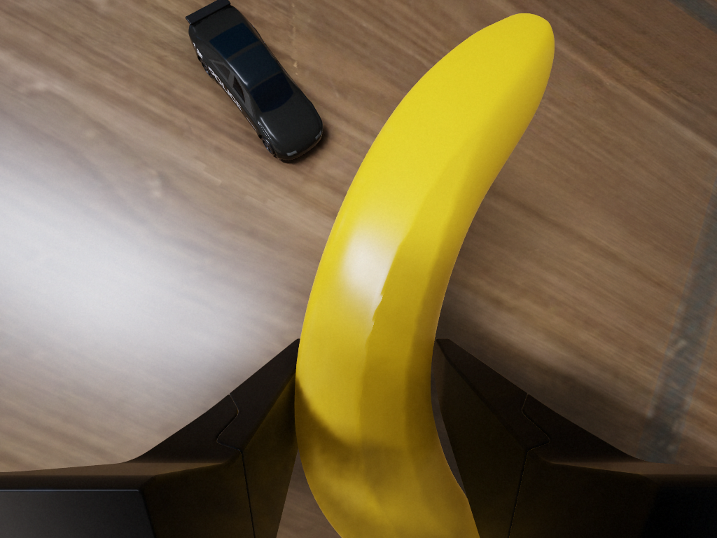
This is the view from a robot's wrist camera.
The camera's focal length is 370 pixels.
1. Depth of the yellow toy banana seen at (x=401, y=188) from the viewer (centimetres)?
~8.5 cm.
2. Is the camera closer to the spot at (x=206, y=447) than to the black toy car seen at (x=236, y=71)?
Yes.
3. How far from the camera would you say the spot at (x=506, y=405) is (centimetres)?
~7.3 cm.
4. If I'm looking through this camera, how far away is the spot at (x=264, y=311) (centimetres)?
~17.1 cm.
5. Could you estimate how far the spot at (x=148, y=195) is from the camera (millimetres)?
~166 mm.
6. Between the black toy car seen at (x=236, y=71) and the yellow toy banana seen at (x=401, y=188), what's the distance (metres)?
~0.118 m.
